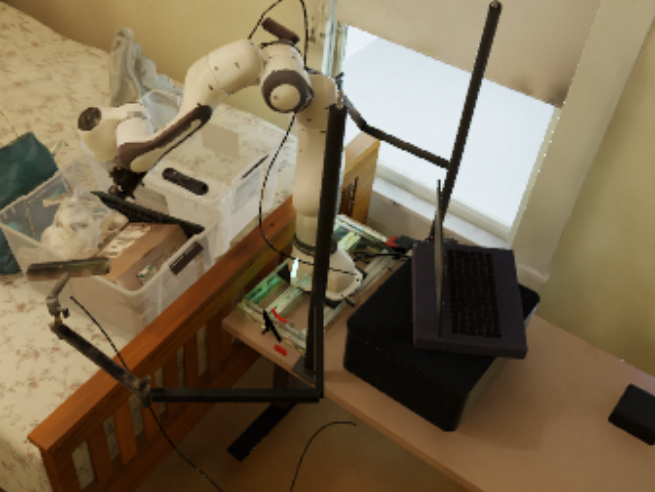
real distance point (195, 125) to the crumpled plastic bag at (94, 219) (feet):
1.7
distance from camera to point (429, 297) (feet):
6.6
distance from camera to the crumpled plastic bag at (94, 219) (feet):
7.1
